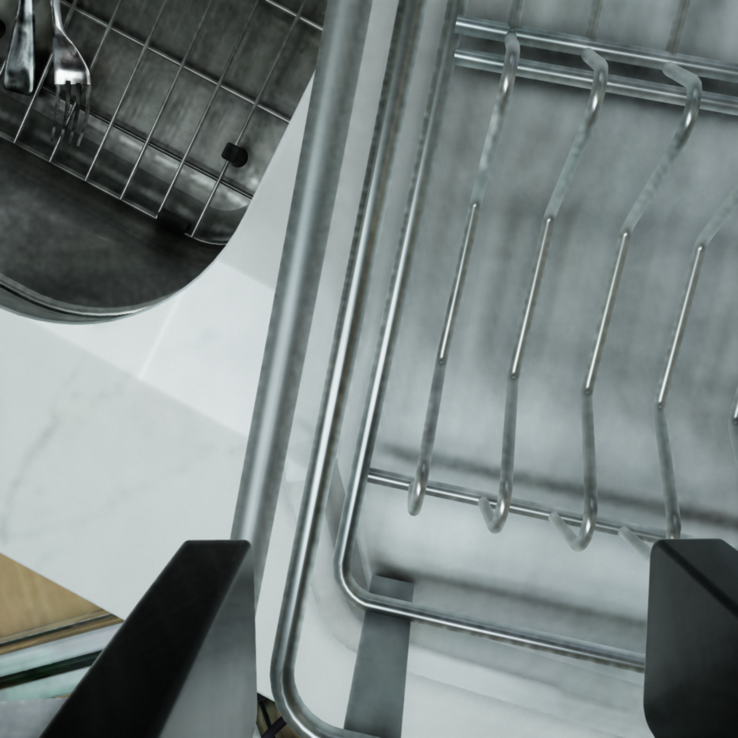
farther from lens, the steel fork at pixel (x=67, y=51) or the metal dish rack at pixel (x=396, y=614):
The steel fork.
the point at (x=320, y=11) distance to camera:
0.468 meters.
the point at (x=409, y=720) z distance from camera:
0.278 meters.
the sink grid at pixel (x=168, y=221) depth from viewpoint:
0.476 meters.
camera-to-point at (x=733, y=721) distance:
0.060 meters.
